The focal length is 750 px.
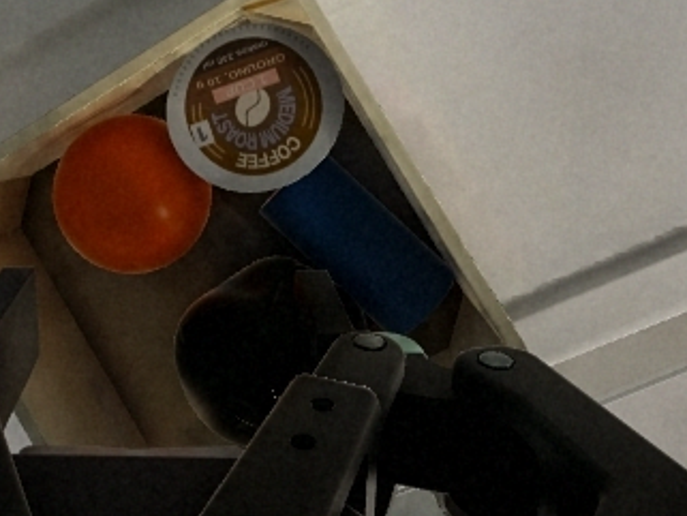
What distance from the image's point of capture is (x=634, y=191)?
0.865 ft

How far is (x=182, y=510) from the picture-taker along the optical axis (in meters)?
0.09

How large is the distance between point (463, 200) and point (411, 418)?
5.80 inches

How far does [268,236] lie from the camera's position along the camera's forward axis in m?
0.26

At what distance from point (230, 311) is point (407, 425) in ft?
0.34

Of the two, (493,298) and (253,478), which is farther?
(493,298)

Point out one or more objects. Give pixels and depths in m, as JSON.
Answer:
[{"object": "orange toy", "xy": [148, 185], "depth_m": 0.206}]

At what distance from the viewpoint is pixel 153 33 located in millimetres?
245

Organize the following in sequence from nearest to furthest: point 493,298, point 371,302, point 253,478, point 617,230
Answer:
point 253,478, point 493,298, point 371,302, point 617,230

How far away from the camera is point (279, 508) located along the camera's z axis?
3.16 inches

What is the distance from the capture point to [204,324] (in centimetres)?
21.8

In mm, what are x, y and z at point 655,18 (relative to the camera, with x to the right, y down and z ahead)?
(95, -75, 246)

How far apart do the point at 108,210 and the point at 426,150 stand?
0.11 metres

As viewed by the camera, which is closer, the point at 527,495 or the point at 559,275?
the point at 527,495

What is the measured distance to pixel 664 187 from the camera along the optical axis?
263 millimetres

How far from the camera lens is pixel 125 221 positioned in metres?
0.21

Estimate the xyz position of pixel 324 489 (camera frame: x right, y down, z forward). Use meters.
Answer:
(-0.003, 0.024, 0.085)

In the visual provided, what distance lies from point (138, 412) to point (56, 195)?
3.63 inches
